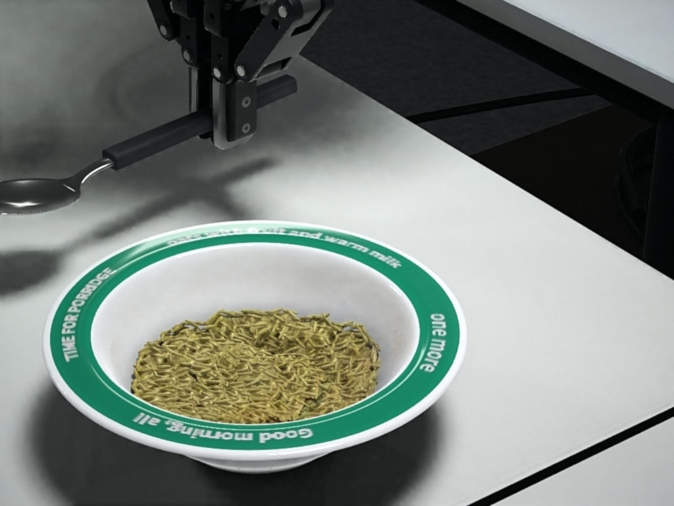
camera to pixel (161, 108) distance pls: About 98.0 centimeters.
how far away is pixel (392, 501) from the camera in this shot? About 69.2 centimeters.
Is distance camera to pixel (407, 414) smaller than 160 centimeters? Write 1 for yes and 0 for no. 1
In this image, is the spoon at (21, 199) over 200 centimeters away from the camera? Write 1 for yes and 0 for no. 0
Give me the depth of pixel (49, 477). About 70.3 centimeters.
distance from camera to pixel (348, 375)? About 72.7 centimeters.
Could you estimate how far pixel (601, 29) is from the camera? About 102.1 centimeters.
